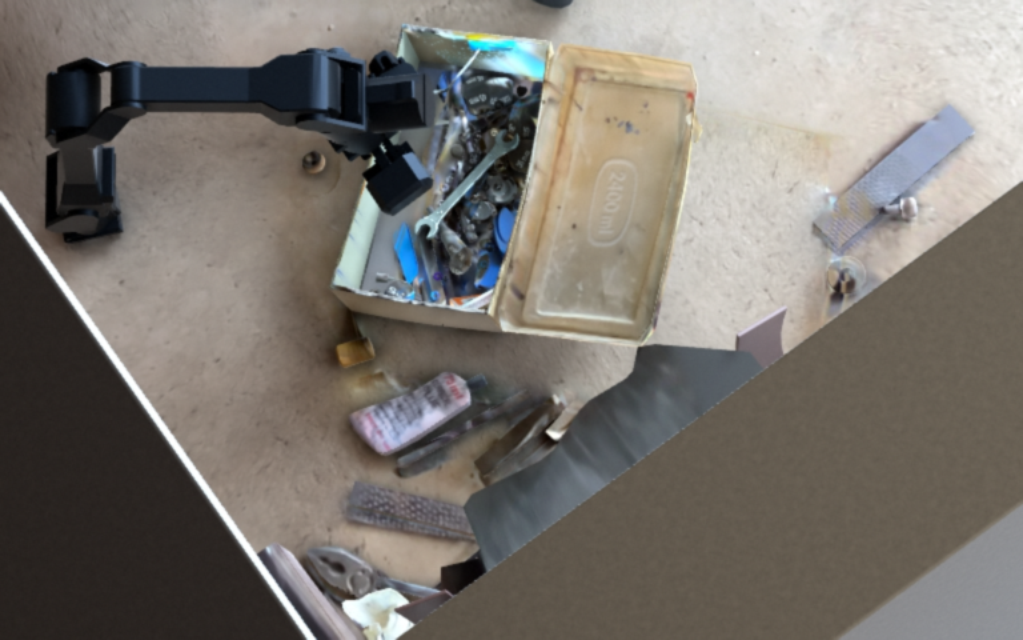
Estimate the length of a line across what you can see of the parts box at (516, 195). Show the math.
True span ≈ 32.4 cm
Edges: (494, 331), (543, 40)
Apparent span = √((543 − 494)² + (331 − 40)²) = 295 px
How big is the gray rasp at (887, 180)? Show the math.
True span ≈ 19.9 cm
Edges: (824, 235), (962, 117)
Apparent span = √((962 − 824)² + (235 − 117)²) = 182 px
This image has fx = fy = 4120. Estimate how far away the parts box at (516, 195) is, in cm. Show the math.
Depth = focal length × true span ÷ apparent span = 4120 × 32.4 ÷ 295 = 452.5 cm
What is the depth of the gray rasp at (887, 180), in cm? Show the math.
Depth = focal length × true span ÷ apparent span = 4120 × 19.9 ÷ 182 = 450.5 cm
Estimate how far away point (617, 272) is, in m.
4.380
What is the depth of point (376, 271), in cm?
453.5
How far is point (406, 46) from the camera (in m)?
4.526
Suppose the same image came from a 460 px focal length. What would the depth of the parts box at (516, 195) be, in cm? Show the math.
Depth = focal length × true span ÷ apparent span = 460 × 32.4 ÷ 295 = 50.5 cm
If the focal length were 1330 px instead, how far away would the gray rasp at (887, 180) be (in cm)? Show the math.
Depth = focal length × true span ÷ apparent span = 1330 × 19.9 ÷ 182 = 145.4 cm
